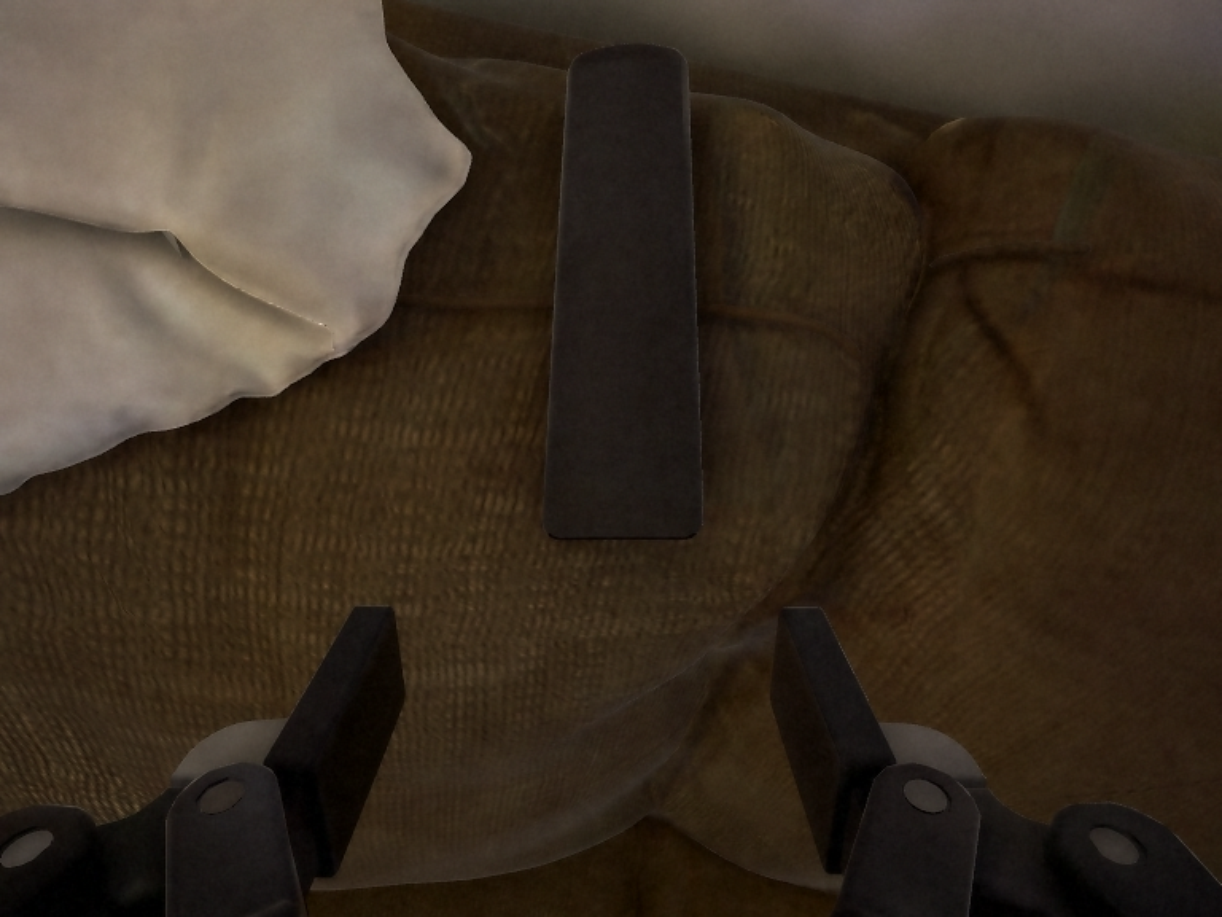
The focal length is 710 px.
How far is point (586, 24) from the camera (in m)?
0.372
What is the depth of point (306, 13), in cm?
20.8
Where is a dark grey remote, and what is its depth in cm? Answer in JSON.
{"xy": [602, 406], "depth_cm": 20.3}
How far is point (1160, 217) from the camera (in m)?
0.227
